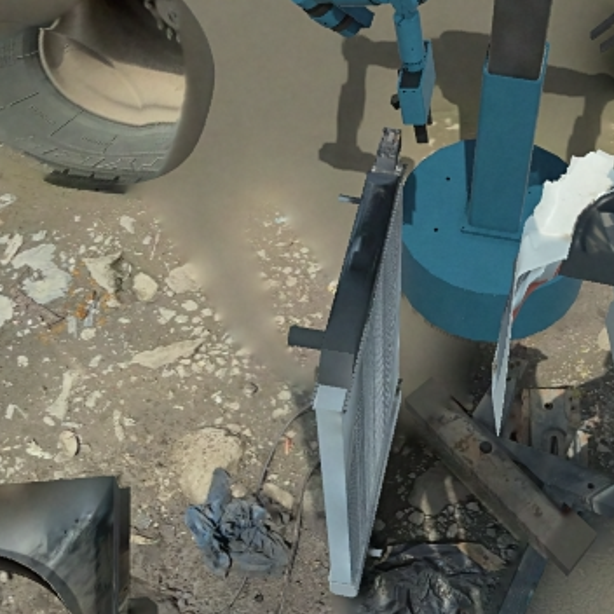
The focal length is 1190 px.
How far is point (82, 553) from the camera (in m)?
3.048
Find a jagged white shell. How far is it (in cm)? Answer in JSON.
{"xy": [574, 185], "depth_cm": 220.1}
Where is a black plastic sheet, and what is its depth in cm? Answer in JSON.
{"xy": [424, 607], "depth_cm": 305.0}
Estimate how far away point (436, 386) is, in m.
3.234
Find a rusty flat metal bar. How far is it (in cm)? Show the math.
Pixel: (552, 531)
Opposite edges: (416, 389), (583, 556)
Size in the image = √((583 − 416)² + (556 − 389)²) = 236 px
Real size ≈ 64.2 cm
Distance = focal length × real size ÷ size in the image = 1190 × 64.2 ÷ 236 = 323.7 cm
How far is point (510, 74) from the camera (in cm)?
278.1
